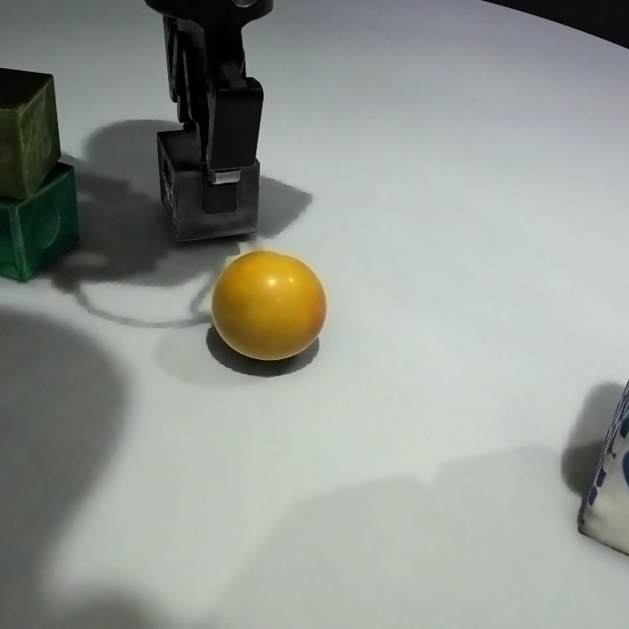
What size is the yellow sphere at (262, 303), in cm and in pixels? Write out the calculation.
Real size ≈ 6.2 cm
Opposite edges: (213, 290), (324, 321)
Size in the image = √((324 - 213)² + (321 - 290)²) = 115 px
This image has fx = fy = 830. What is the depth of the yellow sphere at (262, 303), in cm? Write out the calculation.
Distance = focal length × real size / size in the image = 830 × 6.2 / 115 = 44.7 cm
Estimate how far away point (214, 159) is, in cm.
48.0
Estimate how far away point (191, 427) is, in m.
0.416
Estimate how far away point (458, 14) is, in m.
1.048
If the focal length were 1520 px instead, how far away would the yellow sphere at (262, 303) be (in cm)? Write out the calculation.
Distance = focal length × real size / size in the image = 1520 × 6.2 / 115 = 81.9 cm
